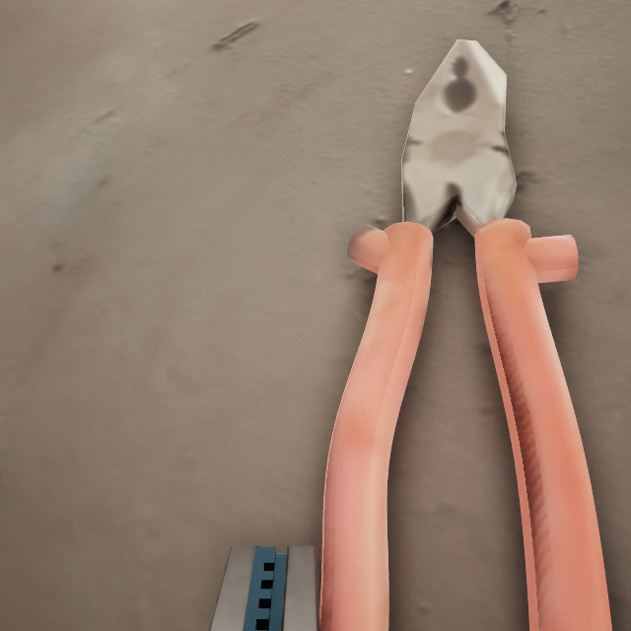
**Moving forward 4.6 cm along where it's aimed, does the hand stay short of the pink handled pliers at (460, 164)? Format: JSON**
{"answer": true}

**Looking at the gripper, is the pink handled pliers off to its left or its right? Format: JSON**
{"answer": "right"}

**where's pixel (357, 384) from the tool tip, lateral vertical and depth
Use centimetres. Format: JSON Count right and down and forward as positive.**
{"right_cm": 1.8, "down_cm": -3.4, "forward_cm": 2.9}

